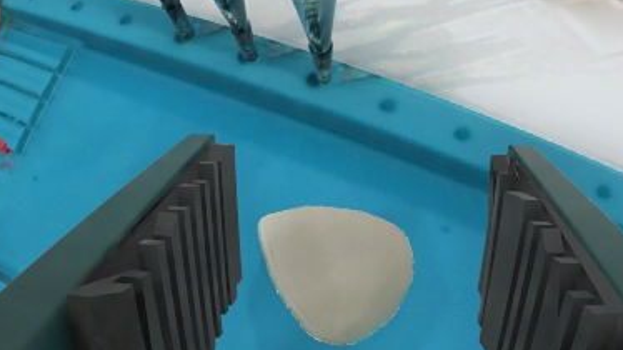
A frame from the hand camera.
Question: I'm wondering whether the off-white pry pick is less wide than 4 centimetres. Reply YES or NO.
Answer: YES

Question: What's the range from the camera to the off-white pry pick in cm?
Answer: 9.9 centimetres

